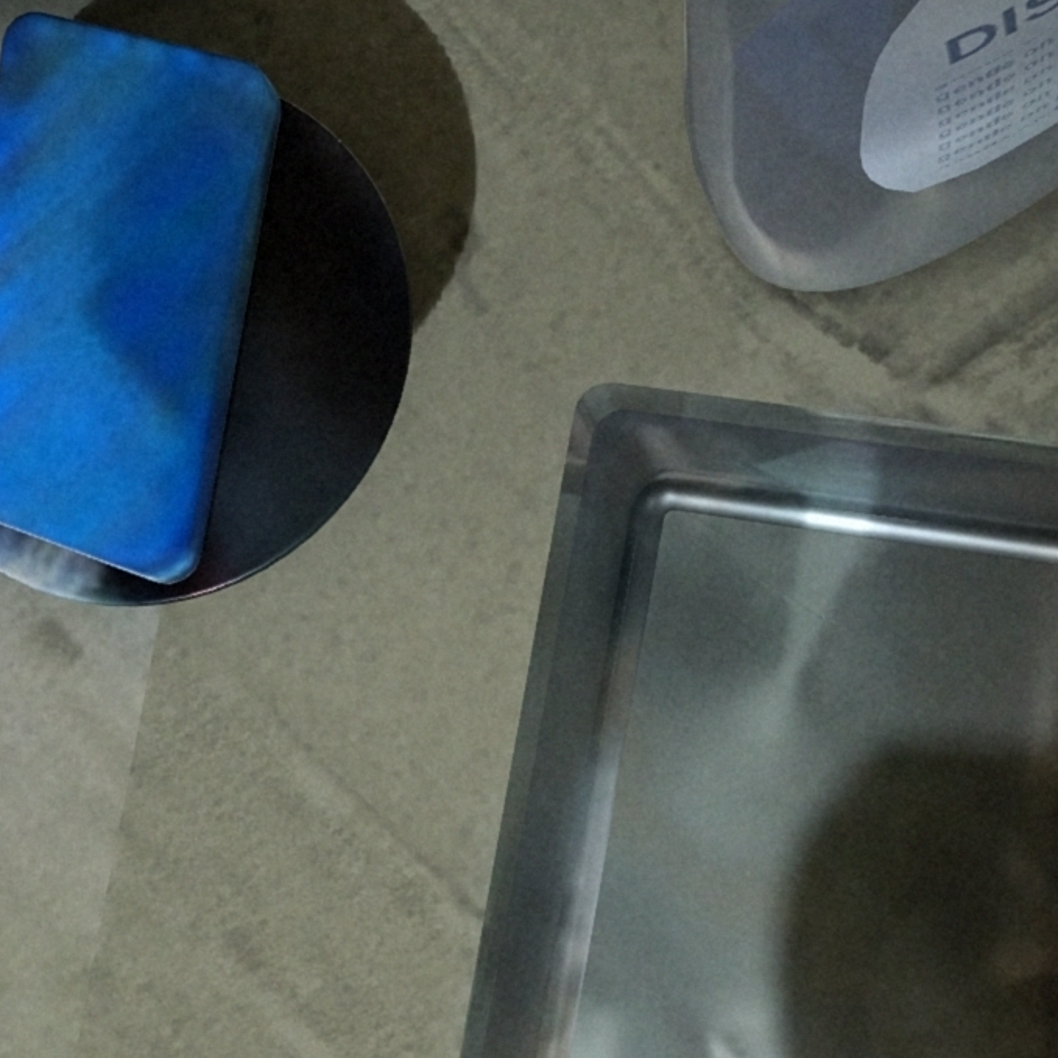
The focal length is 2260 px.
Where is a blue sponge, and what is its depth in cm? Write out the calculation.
Position in the image: (50, 387)
Edges: (56, 545), (148, 37)
Apparent size = √((148 - 56)² + (545 - 37)²) = 516 px
Actual size ≈ 12.4 cm
Depth = focal length × actual size / apparent size = 2260 × 12.4 / 516 = 54.3 cm
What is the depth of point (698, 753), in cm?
71.9
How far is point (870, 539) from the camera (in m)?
0.71
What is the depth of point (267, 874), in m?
0.60
